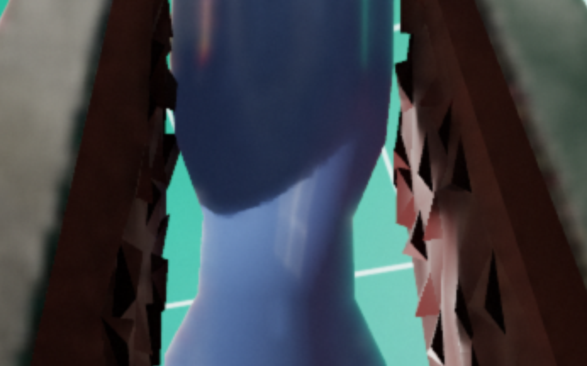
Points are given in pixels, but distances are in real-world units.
Report the point-to-point distance between pixel 206,322 and pixel 421,353. ~0.194 m
Tell which is farther away: pixel 421,353 or pixel 321,51. Pixel 421,353
What's the z-distance of pixel 182,354 from the camera? ~0.070 m
How far off is pixel 331,119 from whoever took this picture? ~0.069 m
So how far away from us is pixel 55,361 in this picture? ~0.039 m
distance from camera to pixel 406,72? ~0.071 m
Let me know the depth of pixel 206,322. ~0.070 m
